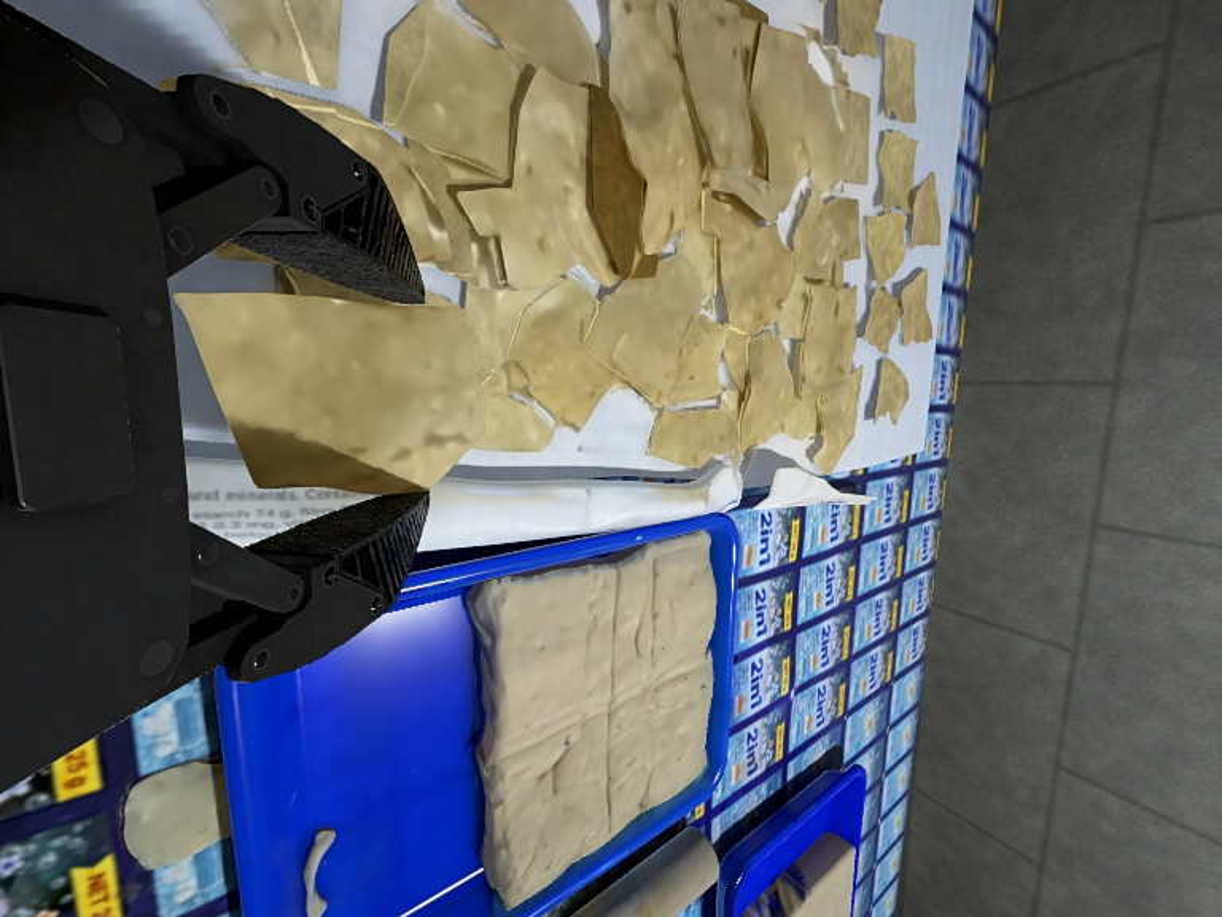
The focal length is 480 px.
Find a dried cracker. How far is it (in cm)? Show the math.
Pixel: (336, 371)
Endpoints: (322, 486), (333, 297)
Size in pixels = √((333 − 322)² + (486 − 297)²) = 189 px
Actual size ≈ 6.6 cm
Distance = focal length × actual size ÷ size in pixels = 480 × 6.6 ÷ 189 = 16.8 cm
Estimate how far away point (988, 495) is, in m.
0.980
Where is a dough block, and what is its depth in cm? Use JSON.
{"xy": [592, 753], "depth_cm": 33.7}
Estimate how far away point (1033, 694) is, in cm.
97.0
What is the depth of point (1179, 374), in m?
0.752
